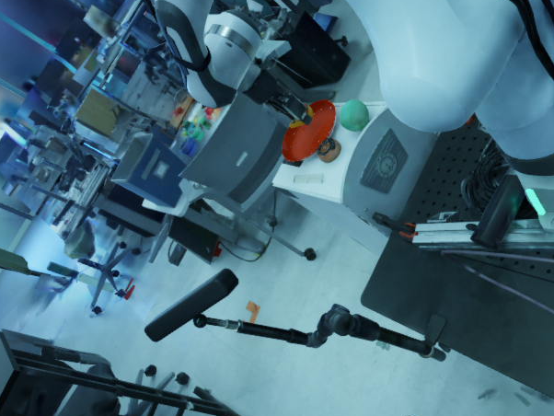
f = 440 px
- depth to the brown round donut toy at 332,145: 99 cm
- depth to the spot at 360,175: 91 cm
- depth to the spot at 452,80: 39 cm
